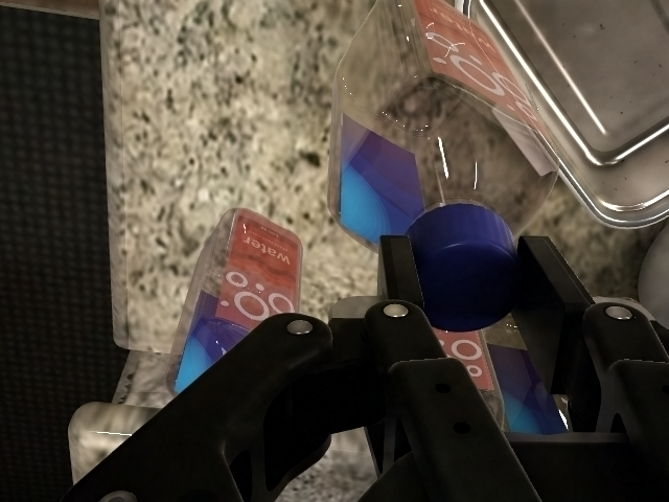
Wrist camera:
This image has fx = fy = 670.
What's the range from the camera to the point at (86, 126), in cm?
136.3 cm.
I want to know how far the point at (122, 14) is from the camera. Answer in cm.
37.2 cm.
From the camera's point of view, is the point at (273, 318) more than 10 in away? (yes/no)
No.
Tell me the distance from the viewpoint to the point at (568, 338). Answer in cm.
13.6 cm.
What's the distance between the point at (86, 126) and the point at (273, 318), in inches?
53.6 in.
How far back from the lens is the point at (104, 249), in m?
1.529 m.
